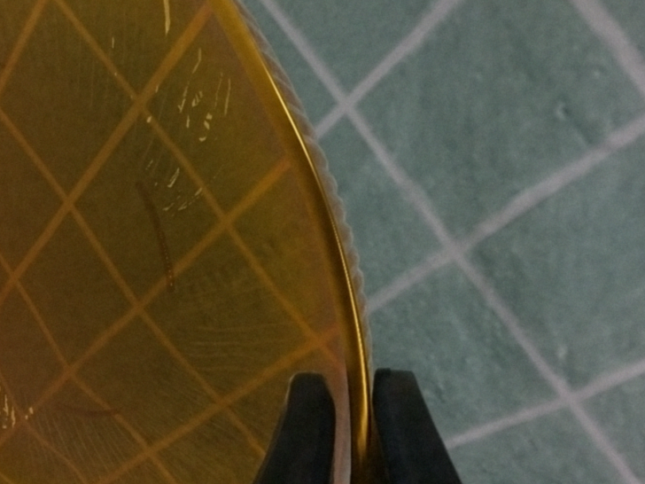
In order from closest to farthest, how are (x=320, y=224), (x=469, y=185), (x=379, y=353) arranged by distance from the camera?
1. (x=320, y=224)
2. (x=469, y=185)
3. (x=379, y=353)

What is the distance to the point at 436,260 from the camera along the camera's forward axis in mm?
128

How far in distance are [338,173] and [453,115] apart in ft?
0.099

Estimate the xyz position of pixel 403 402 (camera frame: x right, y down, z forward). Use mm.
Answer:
(11, 21, 78)

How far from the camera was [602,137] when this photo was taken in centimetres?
10.4

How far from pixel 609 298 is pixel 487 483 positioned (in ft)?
0.193

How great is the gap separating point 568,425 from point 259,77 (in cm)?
10.0

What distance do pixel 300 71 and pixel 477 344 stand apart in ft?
0.237

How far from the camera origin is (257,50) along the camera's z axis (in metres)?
0.071

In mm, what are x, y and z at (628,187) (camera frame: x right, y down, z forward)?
(55, -10, 105)

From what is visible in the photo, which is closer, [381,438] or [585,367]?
[381,438]

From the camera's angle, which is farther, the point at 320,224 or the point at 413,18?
the point at 413,18

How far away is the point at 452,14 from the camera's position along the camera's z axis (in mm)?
110

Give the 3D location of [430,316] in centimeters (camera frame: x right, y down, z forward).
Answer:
(2.5, 1.7, 13.4)

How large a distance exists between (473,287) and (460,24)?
54 millimetres

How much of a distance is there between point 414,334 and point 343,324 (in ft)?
0.221

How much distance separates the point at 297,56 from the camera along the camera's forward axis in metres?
0.130

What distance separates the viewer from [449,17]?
110 mm

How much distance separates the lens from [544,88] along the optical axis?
0.344ft

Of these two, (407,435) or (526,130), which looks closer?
(407,435)

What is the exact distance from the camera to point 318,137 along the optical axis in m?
0.134

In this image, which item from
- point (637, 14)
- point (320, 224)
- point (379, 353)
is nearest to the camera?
point (320, 224)

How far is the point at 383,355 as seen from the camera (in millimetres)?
145
